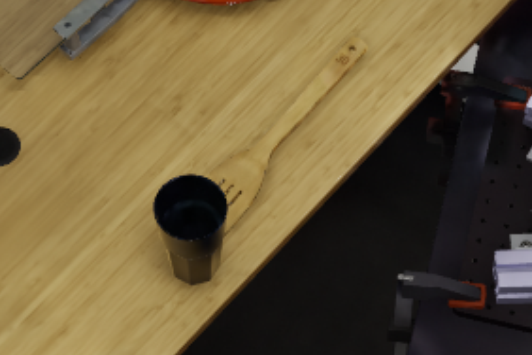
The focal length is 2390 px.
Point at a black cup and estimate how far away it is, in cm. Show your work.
Pixel: (193, 216)
Edges: (160, 237), (226, 220)
Span in pixels = sqrt((226 - 160)^2 + (237 - 220)^2) = 68 px
Physical span ≈ 7.3 cm
Depth = focal length * physical span / span in pixels = 2390 * 7.3 / 68 = 256.6 cm
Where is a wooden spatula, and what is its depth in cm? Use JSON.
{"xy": [253, 170], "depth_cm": 262.7}
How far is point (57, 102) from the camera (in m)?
2.710
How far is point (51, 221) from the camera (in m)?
2.627
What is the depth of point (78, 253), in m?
2.602
